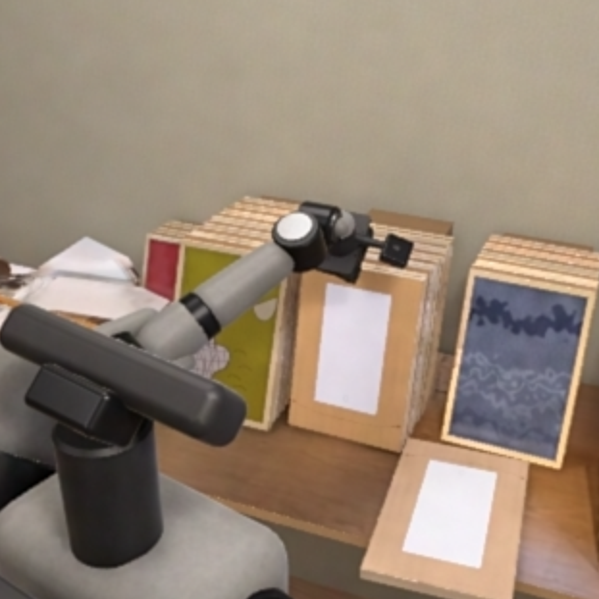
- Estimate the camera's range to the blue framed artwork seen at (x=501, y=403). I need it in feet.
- 4.2 feet.
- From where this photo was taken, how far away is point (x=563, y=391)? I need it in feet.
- 4.1 feet.
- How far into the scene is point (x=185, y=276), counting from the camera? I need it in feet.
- 4.6 feet.
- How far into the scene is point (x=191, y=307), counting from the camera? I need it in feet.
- 3.1 feet.
